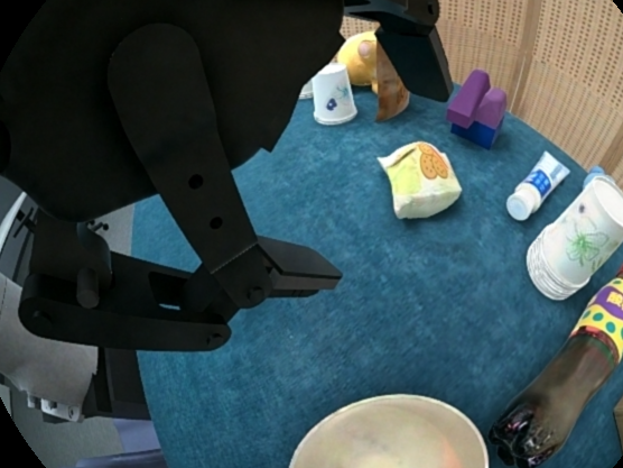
[request] Give me the depth of the white paper cup at x=333, y=110.
a. 986 millimetres
b. 604 millimetres
c. 370 millimetres
[reply] c. 370 millimetres
[request] I'd like the distance from the camera to the snack bag at x=410, y=177.
a. 248 millimetres
b. 988 millimetres
c. 1972 millimetres
d. 495 millimetres
[reply] a. 248 millimetres
[request] Compute the depth difference, the surface at x=321, y=269 minus the surface at x=297, y=39.
a. 33 millimetres
b. 54 millimetres
[reply] b. 54 millimetres
[request] quick q: the surface at x=402, y=186 farther from cam than the surface at x=561, y=253?
a. Yes
b. No
[reply] a. Yes
[request] Calculate the distance from the snack bag at x=410, y=177 to the white paper cup at x=333, y=110.
a. 94 millimetres
b. 412 millimetres
c. 197 millimetres
d. 45 millimetres
[reply] c. 197 millimetres
